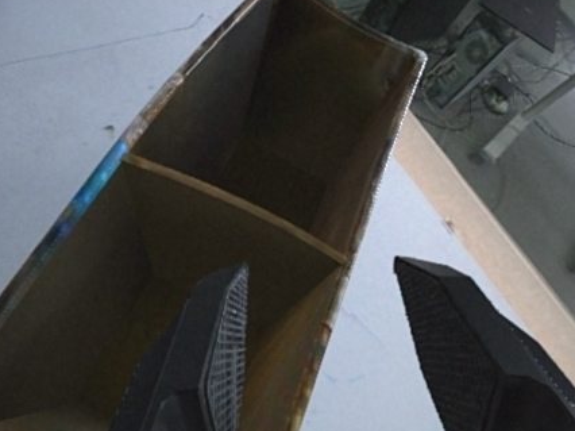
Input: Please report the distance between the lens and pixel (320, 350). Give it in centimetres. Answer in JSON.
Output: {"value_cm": 13.2}
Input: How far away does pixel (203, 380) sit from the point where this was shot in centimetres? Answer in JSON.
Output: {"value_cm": 5.4}
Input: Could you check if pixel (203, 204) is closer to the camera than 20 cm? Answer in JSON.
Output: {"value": true}
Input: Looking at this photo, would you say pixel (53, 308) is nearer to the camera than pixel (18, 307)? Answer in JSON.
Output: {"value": false}
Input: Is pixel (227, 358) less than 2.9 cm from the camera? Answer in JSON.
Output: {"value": false}
